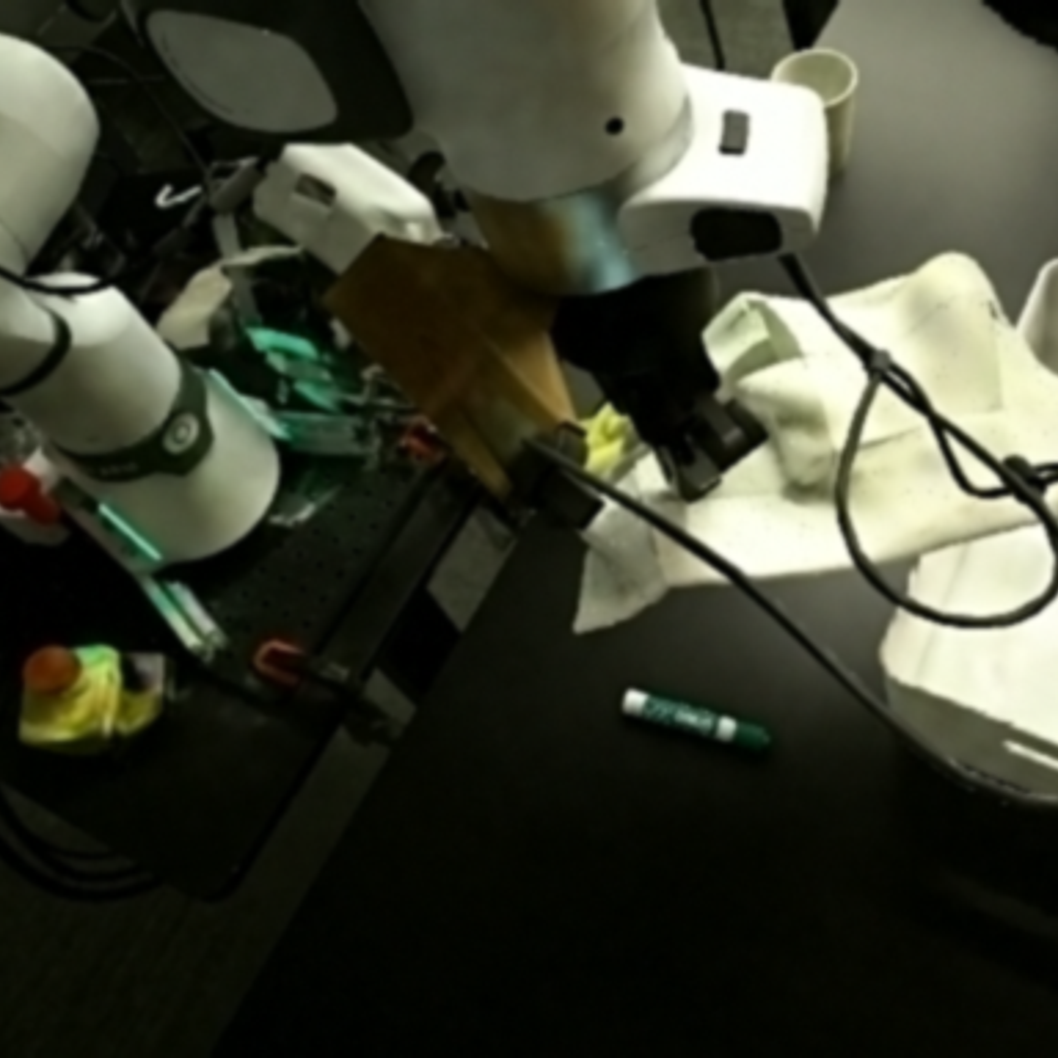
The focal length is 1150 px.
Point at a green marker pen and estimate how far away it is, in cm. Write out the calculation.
Position in the image: (665, 709)
Edges: (625, 700), (732, 730)
Apparent size = √((732 − 625)² + (730 − 700)²) = 111 px
True size ≈ 9.0 cm
Distance = focal length × true size ÷ apparent size = 1150 × 9.0 ÷ 111 = 93.2 cm
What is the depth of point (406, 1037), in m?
0.85
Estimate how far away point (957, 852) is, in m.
0.86
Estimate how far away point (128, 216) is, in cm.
119.7
